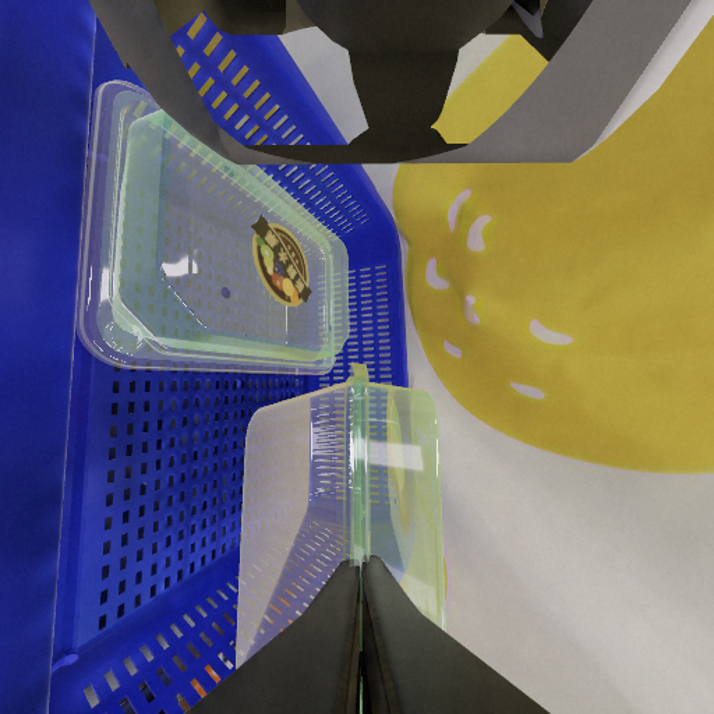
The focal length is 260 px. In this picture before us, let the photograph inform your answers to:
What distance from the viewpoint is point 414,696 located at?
0.026m

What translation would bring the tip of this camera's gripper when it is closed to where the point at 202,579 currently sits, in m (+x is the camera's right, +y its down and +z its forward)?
(-0.107, 0.091, 0.108)

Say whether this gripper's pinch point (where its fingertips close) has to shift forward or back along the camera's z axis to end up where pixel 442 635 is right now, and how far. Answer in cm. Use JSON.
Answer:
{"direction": "back", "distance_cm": 3.7}

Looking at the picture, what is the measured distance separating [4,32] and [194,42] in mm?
99

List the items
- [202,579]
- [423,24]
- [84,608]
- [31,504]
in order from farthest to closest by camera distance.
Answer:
[202,579], [84,608], [31,504], [423,24]

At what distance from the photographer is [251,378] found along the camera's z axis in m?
0.223

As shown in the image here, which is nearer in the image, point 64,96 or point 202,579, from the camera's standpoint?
point 64,96

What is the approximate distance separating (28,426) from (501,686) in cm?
8.8

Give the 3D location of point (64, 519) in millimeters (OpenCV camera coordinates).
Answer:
(-142, 79, 128)

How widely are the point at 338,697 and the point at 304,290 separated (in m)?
0.184

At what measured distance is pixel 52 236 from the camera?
0.058 metres

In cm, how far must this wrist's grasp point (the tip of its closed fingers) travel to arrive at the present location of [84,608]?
15.6

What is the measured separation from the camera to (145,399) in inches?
6.13

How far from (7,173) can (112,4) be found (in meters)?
0.075

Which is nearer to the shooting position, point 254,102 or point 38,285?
point 38,285

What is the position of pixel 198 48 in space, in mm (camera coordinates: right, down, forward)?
(-73, -142, 121)

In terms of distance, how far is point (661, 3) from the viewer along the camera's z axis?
0.010 meters

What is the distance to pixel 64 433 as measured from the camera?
2.31 inches

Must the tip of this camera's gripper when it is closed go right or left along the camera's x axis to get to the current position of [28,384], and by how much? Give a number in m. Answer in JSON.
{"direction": "left", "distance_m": 0.068}

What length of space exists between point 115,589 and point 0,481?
0.474ft

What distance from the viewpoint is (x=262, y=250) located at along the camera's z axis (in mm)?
146

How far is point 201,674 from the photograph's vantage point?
13.2cm

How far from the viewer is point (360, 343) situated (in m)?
0.281

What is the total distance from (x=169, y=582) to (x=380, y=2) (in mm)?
243

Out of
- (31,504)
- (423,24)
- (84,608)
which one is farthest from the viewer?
(84,608)

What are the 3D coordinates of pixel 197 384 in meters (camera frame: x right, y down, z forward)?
(-0.116, 0.020, 0.192)

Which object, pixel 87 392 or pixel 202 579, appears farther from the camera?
pixel 202 579
